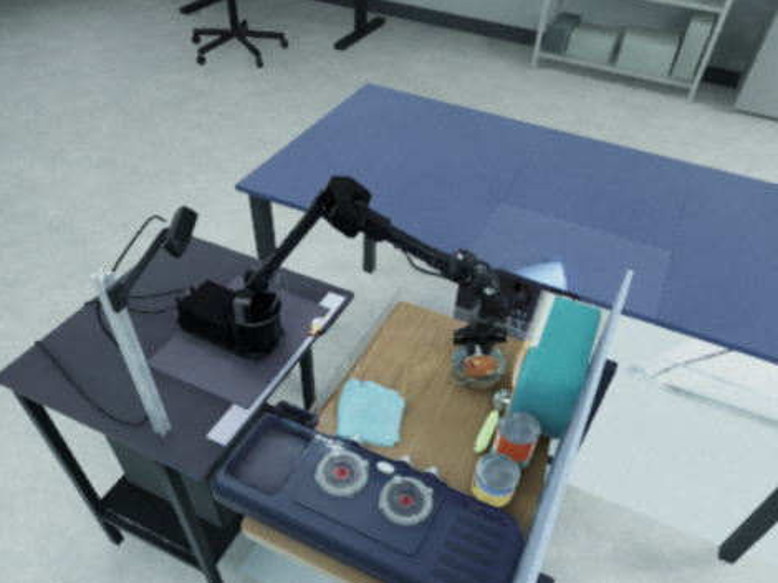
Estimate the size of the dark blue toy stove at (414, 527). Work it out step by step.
Actual size ≈ 47.8 cm
Edge pixels: (240, 442), (514, 577)
Size in pixels = √((514 − 240)² + (577 − 442)²) = 305 px
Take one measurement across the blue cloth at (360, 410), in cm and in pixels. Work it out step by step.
Actual size ≈ 11.6 cm
Edge pixels: (337, 407), (402, 417)
Size in pixels = √((402 − 337)² + (417 − 407)²) = 66 px
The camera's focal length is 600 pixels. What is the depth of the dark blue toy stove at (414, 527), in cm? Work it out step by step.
Distance from the camera = focal length × actual size ÷ size in pixels = 600 × 47.8 ÷ 305 = 94.0 cm
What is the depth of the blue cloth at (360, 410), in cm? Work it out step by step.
Distance from the camera = focal length × actual size ÷ size in pixels = 600 × 11.6 ÷ 66 = 105.5 cm
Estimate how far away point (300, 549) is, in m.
0.893
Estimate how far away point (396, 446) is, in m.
1.028
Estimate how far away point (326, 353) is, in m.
2.103
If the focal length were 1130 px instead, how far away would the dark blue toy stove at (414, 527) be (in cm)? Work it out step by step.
Distance from the camera = focal length × actual size ÷ size in pixels = 1130 × 47.8 ÷ 305 = 177.1 cm
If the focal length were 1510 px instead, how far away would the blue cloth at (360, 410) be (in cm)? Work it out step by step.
Distance from the camera = focal length × actual size ÷ size in pixels = 1510 × 11.6 ÷ 66 = 265.4 cm
